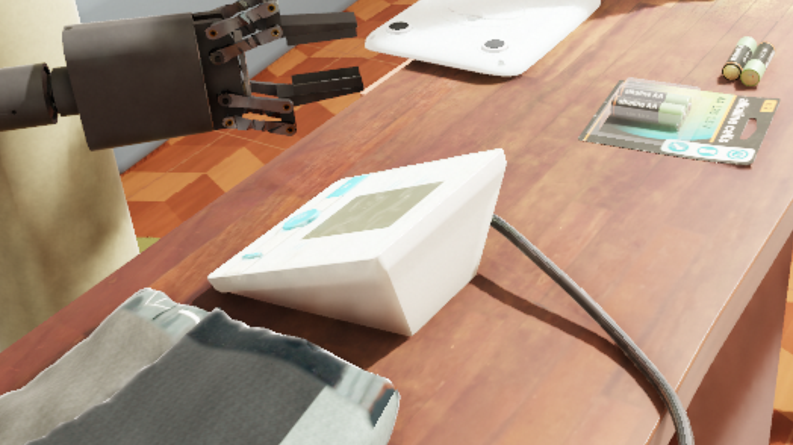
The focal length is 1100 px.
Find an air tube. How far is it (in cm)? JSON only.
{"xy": [671, 400], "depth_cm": 50.2}
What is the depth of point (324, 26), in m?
0.83
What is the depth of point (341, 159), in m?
0.72
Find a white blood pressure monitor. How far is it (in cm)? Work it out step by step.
Position in the image: (430, 238)
Opposite edges: (214, 288), (487, 235)
Apparent size = √((487 − 214)² + (288 − 235)²) = 278 px
True size ≈ 15.0 cm
Depth = focal length × true size ÷ apparent size = 1100 × 15.0 ÷ 278 = 59.4 cm
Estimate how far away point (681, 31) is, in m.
0.86
